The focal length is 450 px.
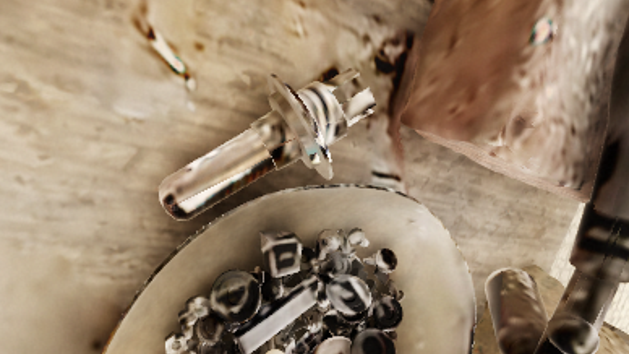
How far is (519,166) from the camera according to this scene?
0.18m

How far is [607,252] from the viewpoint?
0.18 metres

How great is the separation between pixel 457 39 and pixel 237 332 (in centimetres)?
14.4

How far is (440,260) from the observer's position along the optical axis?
0.23 m

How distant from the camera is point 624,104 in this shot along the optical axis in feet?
0.57

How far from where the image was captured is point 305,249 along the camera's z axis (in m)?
0.19

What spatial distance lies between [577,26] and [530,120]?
0.111ft

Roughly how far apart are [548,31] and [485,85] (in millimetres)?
24

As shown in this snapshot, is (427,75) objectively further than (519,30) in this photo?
Yes

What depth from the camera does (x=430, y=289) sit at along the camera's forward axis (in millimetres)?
238

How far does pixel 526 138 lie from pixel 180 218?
12.5 cm

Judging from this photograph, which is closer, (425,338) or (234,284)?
(234,284)

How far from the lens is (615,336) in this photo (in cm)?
27.8

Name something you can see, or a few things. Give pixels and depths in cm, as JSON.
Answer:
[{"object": "small metallic block", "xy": [289, 252], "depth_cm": 17.4}, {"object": "headlight bulb", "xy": [320, 114], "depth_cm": 14.8}, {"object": "small round dark fastener", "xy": [375, 349], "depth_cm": 22.3}]

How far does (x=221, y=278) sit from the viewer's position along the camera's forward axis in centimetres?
16.9

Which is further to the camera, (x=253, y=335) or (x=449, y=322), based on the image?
(x=449, y=322)

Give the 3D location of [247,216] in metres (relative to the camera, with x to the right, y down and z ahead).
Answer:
(-0.025, 0.014, 0.160)

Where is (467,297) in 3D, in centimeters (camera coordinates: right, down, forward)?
(7.4, 5.9, 23.5)
